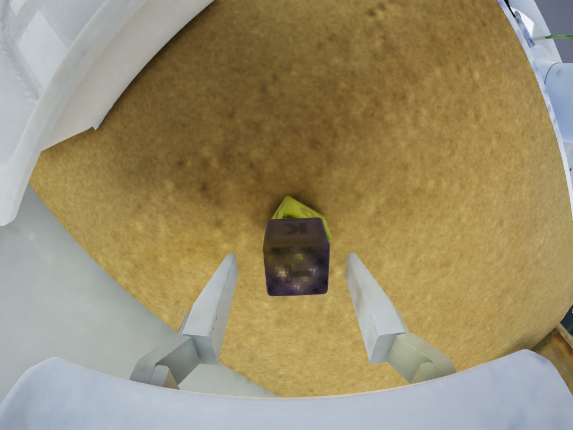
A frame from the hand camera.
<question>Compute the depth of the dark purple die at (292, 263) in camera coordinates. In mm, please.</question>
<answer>146 millimetres</answer>
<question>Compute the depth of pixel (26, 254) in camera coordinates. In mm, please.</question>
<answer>163 millimetres</answer>
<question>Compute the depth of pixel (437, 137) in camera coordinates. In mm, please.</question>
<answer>190 millimetres</answer>
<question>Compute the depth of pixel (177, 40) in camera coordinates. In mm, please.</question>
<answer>160 millimetres</answer>
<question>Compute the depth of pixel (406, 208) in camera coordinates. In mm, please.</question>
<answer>213 millimetres</answer>
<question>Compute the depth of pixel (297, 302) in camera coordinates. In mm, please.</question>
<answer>250 millimetres</answer>
